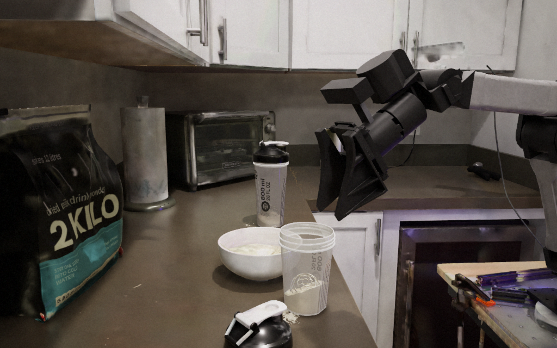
[request] What's the distance to pixel (x=3, y=123) from the camera position?
1. 62.1 cm
2. 109.1 cm
[reply] 1.
[request] What's the distance to the open clear cup at (x=310, y=290) from the camera position?
1. 100.5 cm
2. 67.9 cm
[reply] 2.
[request] What's the distance to the white paper towel roll at (x=144, y=165) from the camera position?
1. 126.4 cm
2. 267.3 cm
[reply] 1.
